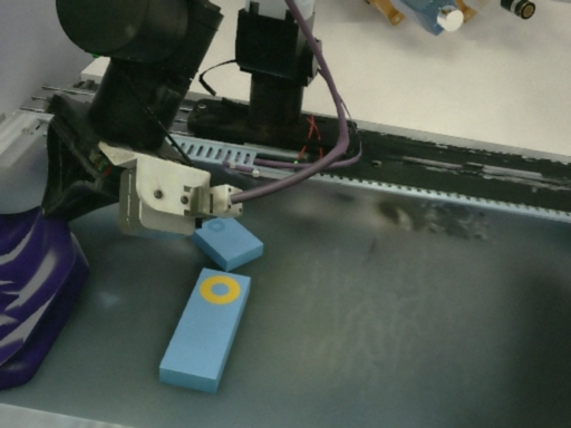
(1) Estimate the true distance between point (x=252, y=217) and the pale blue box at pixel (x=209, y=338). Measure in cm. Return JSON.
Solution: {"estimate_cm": 18}
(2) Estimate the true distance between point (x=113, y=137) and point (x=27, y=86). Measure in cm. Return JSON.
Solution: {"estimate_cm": 43}
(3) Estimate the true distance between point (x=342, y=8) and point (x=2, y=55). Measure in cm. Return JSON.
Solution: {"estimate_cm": 66}
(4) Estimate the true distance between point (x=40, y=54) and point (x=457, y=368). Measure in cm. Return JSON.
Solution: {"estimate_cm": 64}
